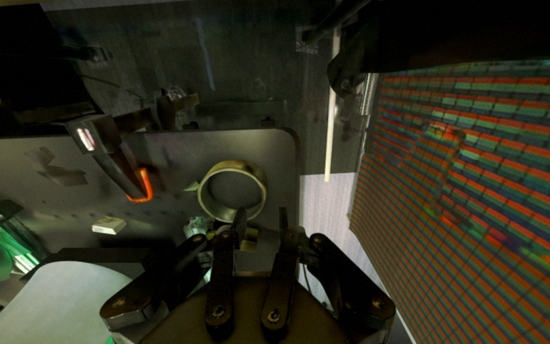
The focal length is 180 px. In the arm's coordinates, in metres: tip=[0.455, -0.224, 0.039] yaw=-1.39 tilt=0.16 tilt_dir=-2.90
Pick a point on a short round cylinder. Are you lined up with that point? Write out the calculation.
Short round cylinder: pixel (220, 210)
Spot straight below the gripper: (265, 185)
Offset right in the picture: about -0.062 m
Offset up in the picture: about -0.040 m
Picture right, in the arm's axes = (cos(yaw), sin(yaw)) = (cos(-1.39), sin(-1.39)) = (0.180, -0.984)
Picture up, in the arm's axes = (-sin(yaw), cos(yaw)) = (0.984, 0.180)
Move = offset right * picture right + offset up * picture up = -0.062 * (0.180, -0.984) + (-0.040) * (0.984, 0.180) = (-0.051, 0.054) m
Goal = tip + move = (0.455, -0.224) + (-0.051, 0.054) = (0.404, -0.170) m
Distance to move = sqrt((-0.051)^2 + 0.054^2) = 0.074 m
Lined up (within 0.02 m)? 0.074 >= 0.02, so no
